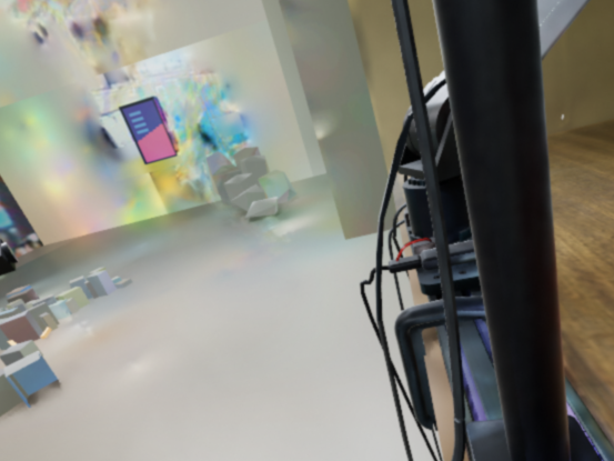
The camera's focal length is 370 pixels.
From the camera, the point at (x=566, y=274) is more distant than the point at (x=484, y=233) by 18.6 centimetres.
Depth-wise, the point at (x=593, y=110) exceeds the thin black cable at pixel (x=410, y=72) by 64.9 centimetres.
Ranking the point at (x=497, y=111) and the point at (x=414, y=368) by depth, the farther comes out as the point at (x=414, y=368).
The point at (x=527, y=270) sits 10.1 centimetres from the camera.
The point at (x=583, y=287) has a depth from the camera of 26.9 centimetres.
The Euclidean distance from the thin black cable at pixel (x=410, y=72) to the point at (x=566, y=274) measures 27.0 centimetres.
